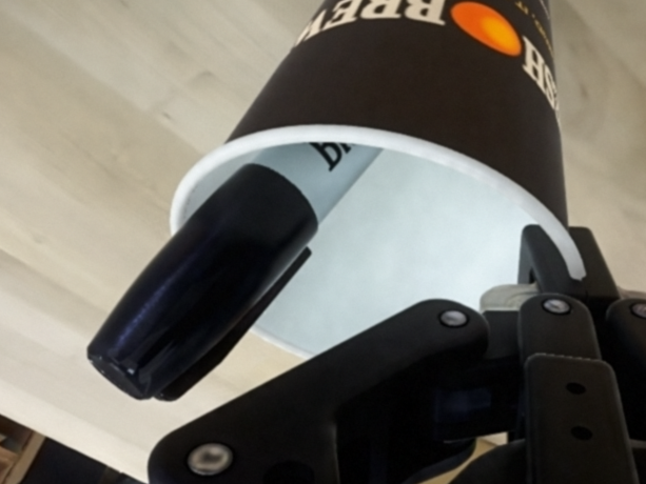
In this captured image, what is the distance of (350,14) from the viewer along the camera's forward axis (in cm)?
15.9

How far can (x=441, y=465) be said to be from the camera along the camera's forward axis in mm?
120

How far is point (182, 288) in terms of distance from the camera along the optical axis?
0.453 feet

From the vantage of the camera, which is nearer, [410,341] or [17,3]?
[410,341]

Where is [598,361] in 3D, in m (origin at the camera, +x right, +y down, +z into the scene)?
(0.038, 0.017, 0.098)

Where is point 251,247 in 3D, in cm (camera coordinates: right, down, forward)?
(-1.4, 0.1, 14.5)

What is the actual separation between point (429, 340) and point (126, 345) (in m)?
0.06

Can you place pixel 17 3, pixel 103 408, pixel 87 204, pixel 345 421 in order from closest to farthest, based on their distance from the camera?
pixel 345 421
pixel 17 3
pixel 87 204
pixel 103 408

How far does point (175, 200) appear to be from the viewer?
14.9 centimetres

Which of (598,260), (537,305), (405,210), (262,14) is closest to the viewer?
(537,305)

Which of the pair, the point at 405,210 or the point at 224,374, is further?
the point at 224,374

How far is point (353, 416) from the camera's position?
0.328 ft

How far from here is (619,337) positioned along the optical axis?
11.4cm

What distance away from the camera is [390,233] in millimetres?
209

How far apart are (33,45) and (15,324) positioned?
0.826ft

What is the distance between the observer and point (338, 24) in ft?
0.52

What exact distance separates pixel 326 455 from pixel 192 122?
256 millimetres

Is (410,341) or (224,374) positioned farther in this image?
(224,374)

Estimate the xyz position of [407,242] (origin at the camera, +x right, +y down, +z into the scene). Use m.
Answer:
(0.024, 0.000, 0.207)

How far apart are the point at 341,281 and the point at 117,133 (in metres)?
0.18

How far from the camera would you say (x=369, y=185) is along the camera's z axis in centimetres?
21.6

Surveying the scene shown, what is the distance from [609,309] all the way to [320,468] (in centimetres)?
6.2

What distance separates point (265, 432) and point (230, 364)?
1.297 ft
